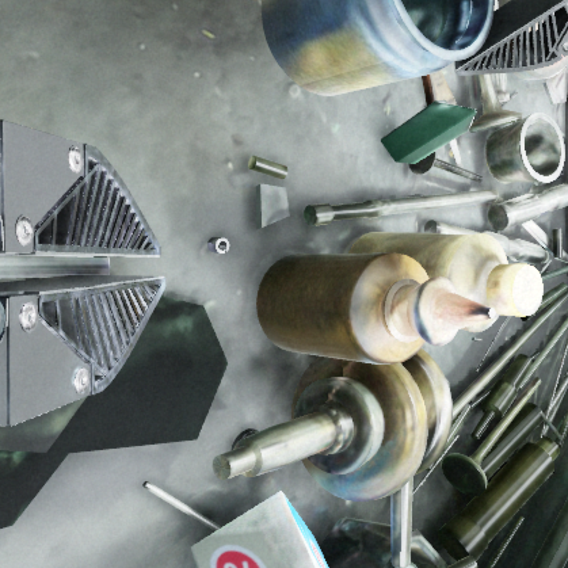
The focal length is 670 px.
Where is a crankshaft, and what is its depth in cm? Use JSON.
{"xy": [366, 412], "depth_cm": 35.3}
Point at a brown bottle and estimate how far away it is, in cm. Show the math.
Position in the image: (317, 320)
Opposite edges: (338, 359), (345, 253)
Size in pixels = √((345 − 338)² + (359 − 253)²) = 106 px
Physical size ≈ 5.4 cm
Depth = focal length × physical size / size in pixels = 670 × 5.4 / 106 = 34.1 cm
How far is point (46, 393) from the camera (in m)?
0.133
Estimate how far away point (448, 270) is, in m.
0.359
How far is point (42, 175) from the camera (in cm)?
13.2
